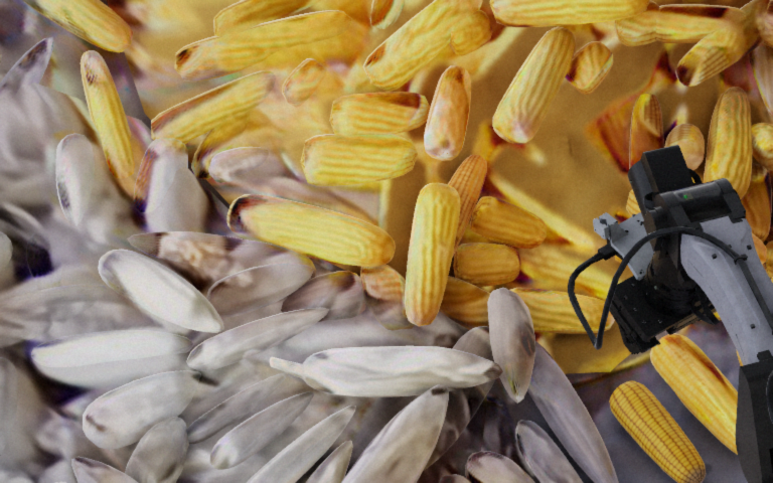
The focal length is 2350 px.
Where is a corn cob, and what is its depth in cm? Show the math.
Location: (728, 137)
Opposite edges: (707, 139), (751, 144)
Apparent size = sqrt((751 - 707)**2 + (144 - 139)**2) = 44 px
True size ~ 5.1 cm
Distance from the camera = focal length * true size / apparent size = 2350 * 5.1 / 44 = 272.4 cm
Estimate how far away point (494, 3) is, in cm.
271.5
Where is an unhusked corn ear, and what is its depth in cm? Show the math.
Location: (356, 368)
Opposite edges: (291, 374), (501, 368)
Apparent size = sqrt((501 - 291)**2 + (374 - 368)**2) = 210 px
True size ~ 23.1 cm
Distance from the camera = focal length * true size / apparent size = 2350 * 23.1 / 210 = 258.5 cm
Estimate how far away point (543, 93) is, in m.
2.672
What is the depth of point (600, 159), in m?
2.750
